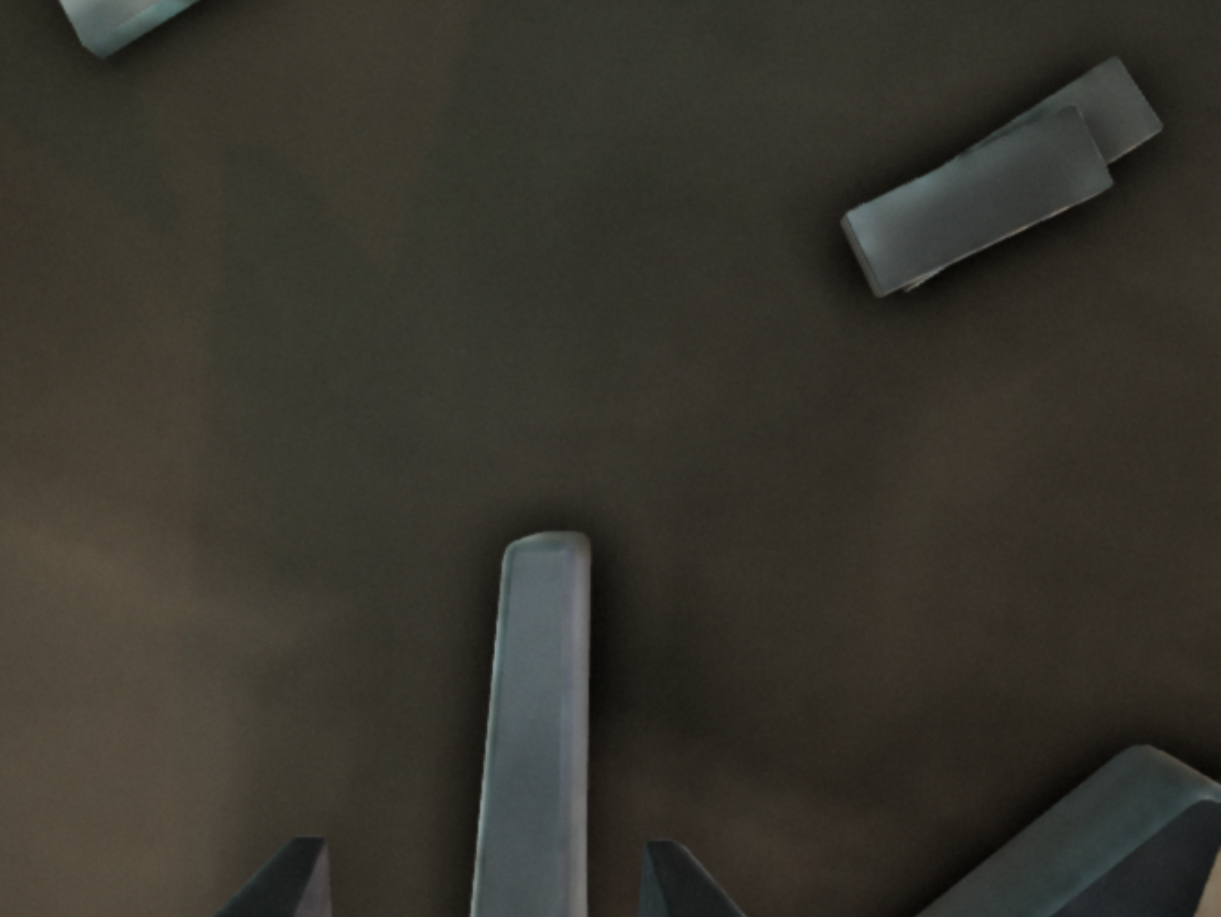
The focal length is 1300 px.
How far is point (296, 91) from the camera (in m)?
0.152
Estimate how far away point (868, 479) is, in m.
0.145
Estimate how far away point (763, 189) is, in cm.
14.6
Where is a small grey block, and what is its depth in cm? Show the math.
Pixel: (1040, 158)
Endpoints: (856, 257), (1093, 144)
Span in pixels = sqrt((1093 - 856)^2 + (257 - 144)^2) = 263 px
Actual span: about 2.6 cm
Depth = focal length * actual span / span in pixels = 1300 * 2.6 / 263 = 12.9 cm
